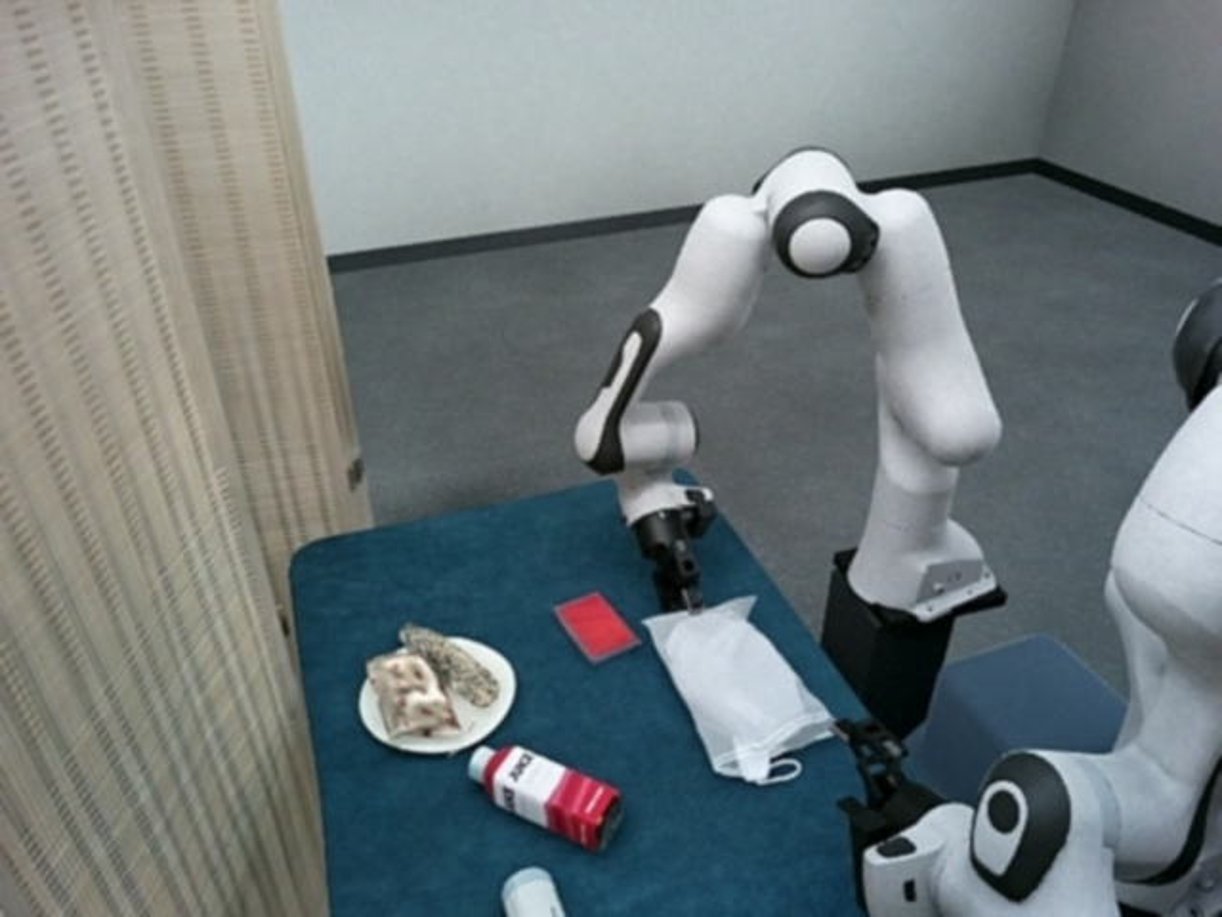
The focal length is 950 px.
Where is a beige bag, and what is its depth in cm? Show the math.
Pixel: (407, 700)
Edges: (378, 708), (444, 686)
Size in pixels = √((444 − 378)² + (708 − 686)²) = 70 px
Real size ≈ 9.4 cm
Depth = focal length × real size / size in pixels = 950 × 9.4 / 70 = 127.6 cm
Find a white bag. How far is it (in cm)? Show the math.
Pixel: (743, 688)
Edges: (687, 702), (780, 657)
Size in pixels = √((780 − 687)² + (702 − 657)²) = 103 px
Real size ≈ 14.2 cm
Depth = focal length × real size / size in pixels = 950 × 14.2 / 103 = 131.0 cm
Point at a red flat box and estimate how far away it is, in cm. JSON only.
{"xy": [600, 640], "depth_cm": 138.4}
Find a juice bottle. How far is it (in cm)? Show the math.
Pixel: (571, 807)
Edges: (487, 764), (618, 826)
Size in pixels = √((618 − 487)² + (826 − 764)²) = 145 px
Real size ≈ 17.3 cm
Depth = focal length × real size / size in pixels = 950 × 17.3 / 145 = 113.3 cm
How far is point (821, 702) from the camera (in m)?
1.298
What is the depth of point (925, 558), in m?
1.383
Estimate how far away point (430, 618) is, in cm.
144.0
